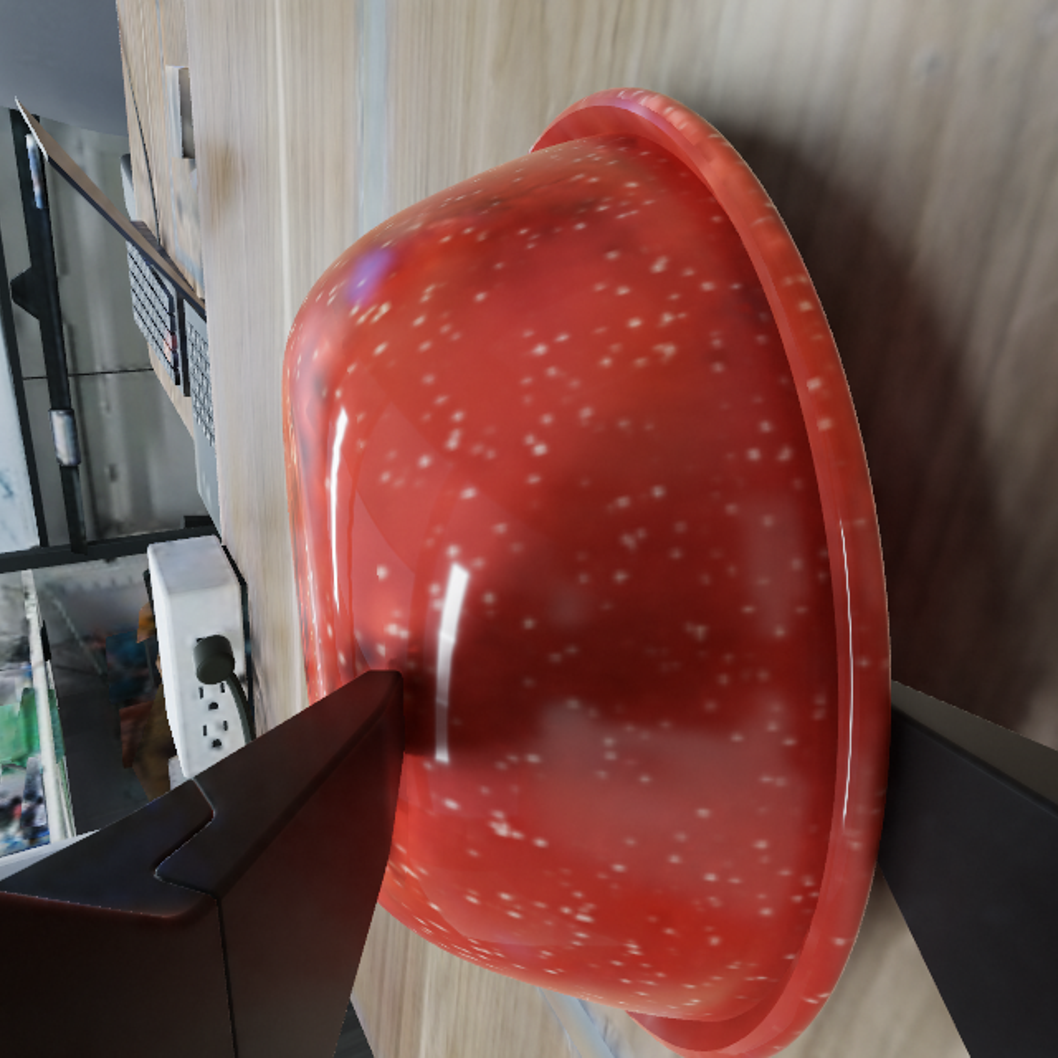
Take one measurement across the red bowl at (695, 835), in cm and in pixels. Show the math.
Actual size ≈ 12.9 cm
Edges: (544, 129), (634, 1021)
Size in pixels = √((634 - 544)² + (1021 - 129)²) = 897 px
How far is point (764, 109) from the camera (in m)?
0.139
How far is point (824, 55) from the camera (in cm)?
12.8
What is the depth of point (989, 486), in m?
0.116
